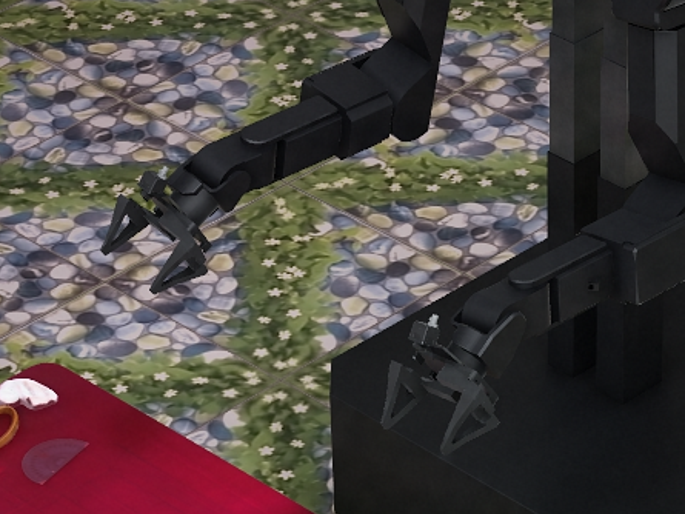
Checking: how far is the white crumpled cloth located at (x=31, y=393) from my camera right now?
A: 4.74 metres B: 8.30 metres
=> A: 4.74 metres
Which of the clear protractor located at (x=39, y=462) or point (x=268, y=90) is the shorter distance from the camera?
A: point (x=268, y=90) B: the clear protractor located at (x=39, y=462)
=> B: the clear protractor located at (x=39, y=462)
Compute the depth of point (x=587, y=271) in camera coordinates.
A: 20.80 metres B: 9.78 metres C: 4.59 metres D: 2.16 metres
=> C: 4.59 metres
